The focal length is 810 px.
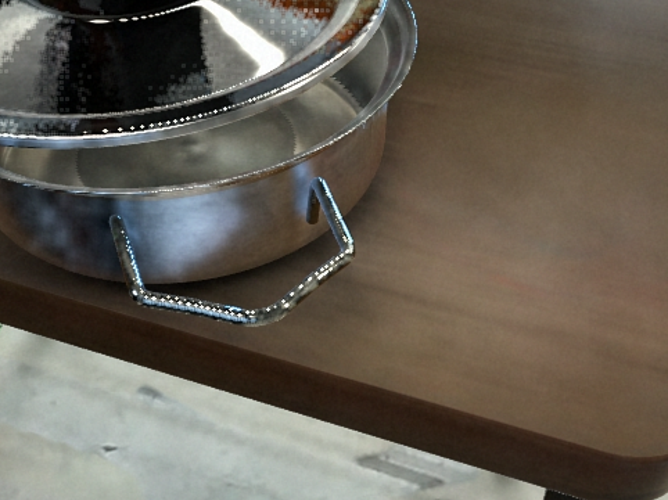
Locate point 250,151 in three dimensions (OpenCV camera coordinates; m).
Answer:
(-0.019, -0.022, 0.180)

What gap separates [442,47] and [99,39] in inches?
4.15

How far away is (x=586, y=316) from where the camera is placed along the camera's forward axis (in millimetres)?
146

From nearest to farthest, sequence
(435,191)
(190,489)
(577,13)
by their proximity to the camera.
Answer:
(435,191) < (577,13) < (190,489)

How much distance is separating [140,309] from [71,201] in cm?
2.5

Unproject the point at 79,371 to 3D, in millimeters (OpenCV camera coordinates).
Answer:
(-314, 150, 1001)

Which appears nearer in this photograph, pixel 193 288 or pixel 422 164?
pixel 193 288

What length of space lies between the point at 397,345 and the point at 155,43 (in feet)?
0.21

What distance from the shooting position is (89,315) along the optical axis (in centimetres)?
15.2

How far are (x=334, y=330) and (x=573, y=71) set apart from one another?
0.337ft

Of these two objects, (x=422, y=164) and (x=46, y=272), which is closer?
(x=46, y=272)

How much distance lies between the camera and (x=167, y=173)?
0.573 feet

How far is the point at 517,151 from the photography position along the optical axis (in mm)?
180

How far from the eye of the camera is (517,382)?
13.6 centimetres

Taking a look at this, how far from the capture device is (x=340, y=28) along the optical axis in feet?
0.44

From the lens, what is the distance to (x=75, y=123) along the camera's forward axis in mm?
115

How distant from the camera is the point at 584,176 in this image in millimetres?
174

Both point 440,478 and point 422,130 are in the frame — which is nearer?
point 422,130

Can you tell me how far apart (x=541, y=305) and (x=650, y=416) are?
2.8 cm

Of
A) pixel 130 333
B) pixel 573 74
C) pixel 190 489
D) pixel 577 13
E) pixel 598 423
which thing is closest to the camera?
pixel 598 423

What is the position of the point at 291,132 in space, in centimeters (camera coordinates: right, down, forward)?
(-1.0, -2.7, 18.5)

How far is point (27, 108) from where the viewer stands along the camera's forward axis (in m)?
0.12

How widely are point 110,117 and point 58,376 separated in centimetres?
94.8
